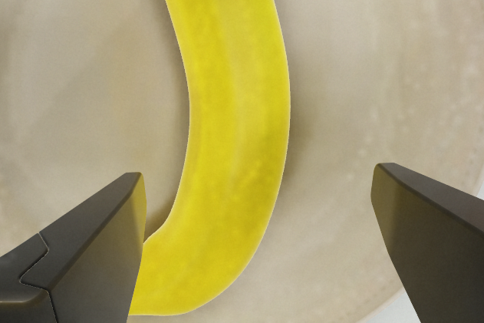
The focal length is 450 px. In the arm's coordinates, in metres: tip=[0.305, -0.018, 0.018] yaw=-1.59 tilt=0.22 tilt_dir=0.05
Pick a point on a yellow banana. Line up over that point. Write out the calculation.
Yellow banana: pixel (236, 65)
Where the gripper would land: (248, 151)
Offset right in the image ≈ -0.004 m
Offset up in the image ≈ 0.028 m
Image right, in the arm's axes = (cos(yaw), sin(yaw)) = (cos(-1.59), sin(-1.59)) = (-0.019, -1.000)
Image up, in the arm's axes = (-sin(yaw), cos(yaw)) = (1.000, -0.019)
Move = offset right × image right + offset up × image up = -0.004 × (-0.019, -1.000) + 0.028 × (1.000, -0.019) = (0.028, 0.003) m
Goal = tip + move = (0.305, -0.018) + (0.028, 0.003) = (0.333, -0.015) m
Distance to move = √(0.028² + 0.003²) = 0.028 m
Lined up before moving (within 0.02 m)? 0.028 ≥ 0.02, so no
